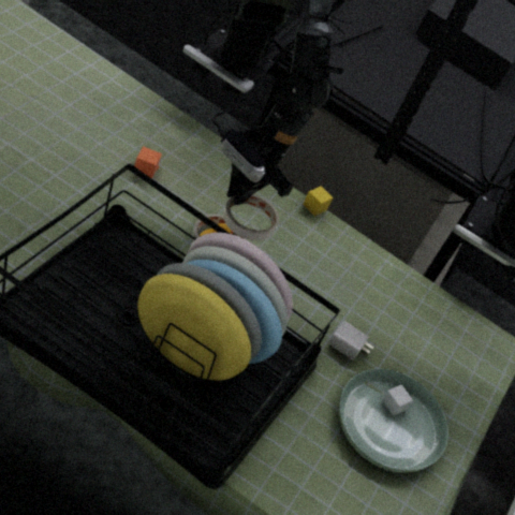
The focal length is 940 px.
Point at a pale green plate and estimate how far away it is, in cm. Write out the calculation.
Location: (364, 406)
Endpoints: (351, 378), (434, 462)
Size in pixels = sqrt((434 - 351)^2 + (462 - 378)^2) = 118 px
True size: about 18.4 cm
Distance from the camera = focal length * true size / size in pixels = 940 * 18.4 / 118 = 146.6 cm
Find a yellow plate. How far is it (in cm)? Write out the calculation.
Location: (234, 356)
Endpoints: (141, 290), (249, 359)
Size in pixels = sqrt((249 - 141)^2 + (359 - 290)^2) = 128 px
True size: about 17.7 cm
Distance from the camera = focal length * true size / size in pixels = 940 * 17.7 / 128 = 130.0 cm
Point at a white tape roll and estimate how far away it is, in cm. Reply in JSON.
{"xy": [258, 200], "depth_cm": 158.2}
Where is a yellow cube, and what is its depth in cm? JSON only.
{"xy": [320, 200], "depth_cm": 172.0}
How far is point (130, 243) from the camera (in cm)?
150.3
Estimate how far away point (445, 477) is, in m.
1.461
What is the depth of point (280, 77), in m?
1.905
